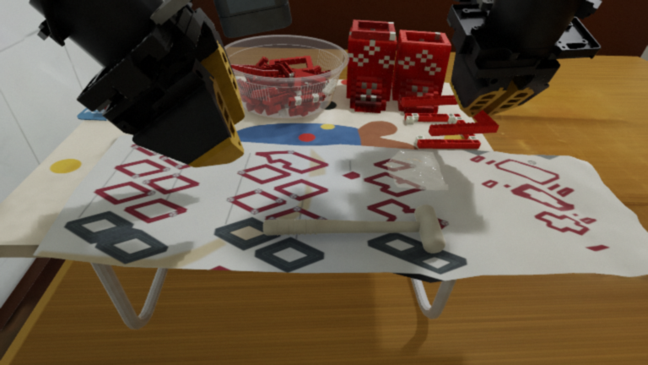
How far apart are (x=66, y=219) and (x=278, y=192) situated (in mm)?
179

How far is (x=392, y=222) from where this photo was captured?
11.56 inches

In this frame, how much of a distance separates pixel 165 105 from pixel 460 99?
0.835ft

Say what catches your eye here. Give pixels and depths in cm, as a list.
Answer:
- small white plastic mallet (427, 212): 29.7 cm
- large red block box (378, 71): 48.1 cm
- small clear bag (413, 173): 36.6 cm

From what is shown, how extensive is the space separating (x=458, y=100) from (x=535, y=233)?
0.137m

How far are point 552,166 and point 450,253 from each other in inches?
7.73

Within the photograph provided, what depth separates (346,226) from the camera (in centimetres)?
29.0

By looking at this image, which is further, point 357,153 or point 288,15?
point 357,153

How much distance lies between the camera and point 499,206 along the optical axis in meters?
0.335

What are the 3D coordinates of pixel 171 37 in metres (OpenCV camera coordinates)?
(-0.090, -0.085, 0.209)

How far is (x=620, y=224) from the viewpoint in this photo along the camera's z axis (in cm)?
32.8

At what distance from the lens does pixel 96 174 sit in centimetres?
34.8

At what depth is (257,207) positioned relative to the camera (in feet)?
1.053

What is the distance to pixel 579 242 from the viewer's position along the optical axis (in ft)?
0.989

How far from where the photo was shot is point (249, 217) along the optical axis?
31.0 centimetres

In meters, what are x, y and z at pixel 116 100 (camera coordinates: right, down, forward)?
(-0.133, -0.052, 0.227)

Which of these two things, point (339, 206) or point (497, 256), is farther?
point (339, 206)

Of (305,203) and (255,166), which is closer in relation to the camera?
(305,203)
